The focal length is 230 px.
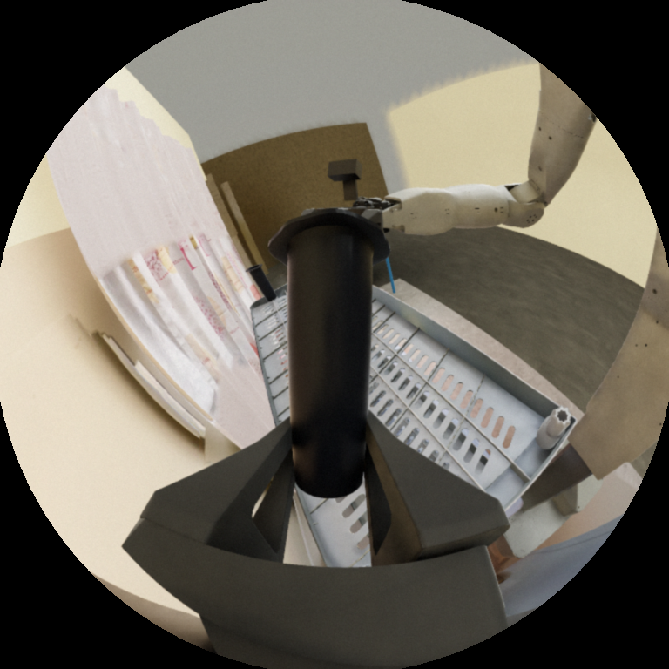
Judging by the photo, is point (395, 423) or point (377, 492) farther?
point (395, 423)

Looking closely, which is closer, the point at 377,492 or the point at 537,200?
the point at 377,492

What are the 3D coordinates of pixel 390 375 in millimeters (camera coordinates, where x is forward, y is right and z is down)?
(306, 75, 55)

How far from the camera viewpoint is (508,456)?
0.524ft

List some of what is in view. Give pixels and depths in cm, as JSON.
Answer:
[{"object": "black tube", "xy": [336, 421], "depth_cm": 7.7}, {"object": "grey plastic shelf rack", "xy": [532, 413], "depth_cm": 18.6}]

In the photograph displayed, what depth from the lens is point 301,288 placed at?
0.080 metres

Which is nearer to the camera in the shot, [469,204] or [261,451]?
[261,451]

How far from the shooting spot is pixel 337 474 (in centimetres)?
7.8

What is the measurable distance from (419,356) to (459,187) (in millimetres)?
364

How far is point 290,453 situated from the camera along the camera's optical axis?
3.60 inches

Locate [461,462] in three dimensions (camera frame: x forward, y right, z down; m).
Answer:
(0.181, 0.122, 0.123)

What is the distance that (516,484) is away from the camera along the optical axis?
144 millimetres

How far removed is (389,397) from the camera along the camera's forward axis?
276mm

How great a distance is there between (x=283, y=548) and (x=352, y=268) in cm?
11.1

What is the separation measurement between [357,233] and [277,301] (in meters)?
0.546

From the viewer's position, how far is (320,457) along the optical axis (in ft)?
0.254

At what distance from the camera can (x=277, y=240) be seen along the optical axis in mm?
84

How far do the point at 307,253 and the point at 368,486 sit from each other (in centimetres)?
9.0
